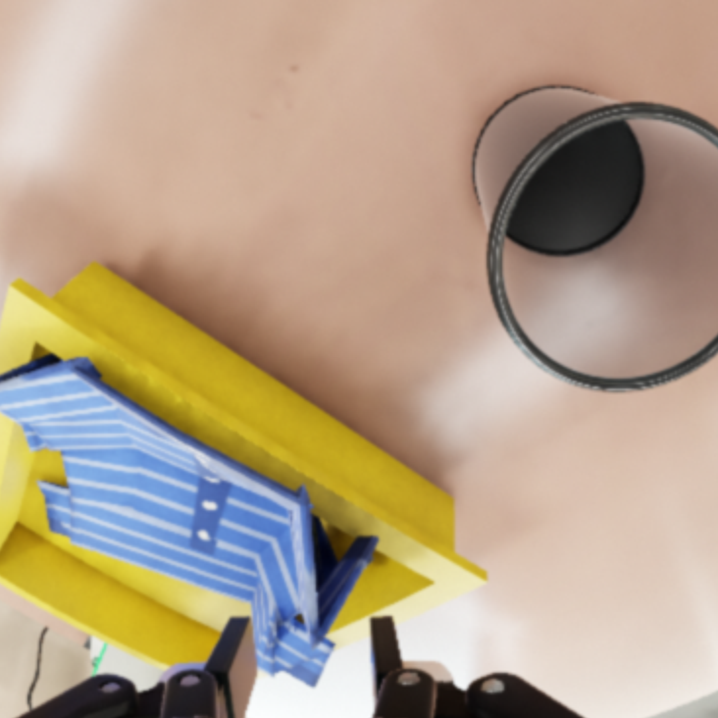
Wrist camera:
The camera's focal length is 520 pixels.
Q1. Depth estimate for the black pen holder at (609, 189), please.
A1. About 0.21m

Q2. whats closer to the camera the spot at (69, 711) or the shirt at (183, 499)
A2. The spot at (69, 711)

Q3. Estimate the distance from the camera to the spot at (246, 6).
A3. About 0.19m

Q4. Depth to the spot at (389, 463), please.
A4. About 0.31m

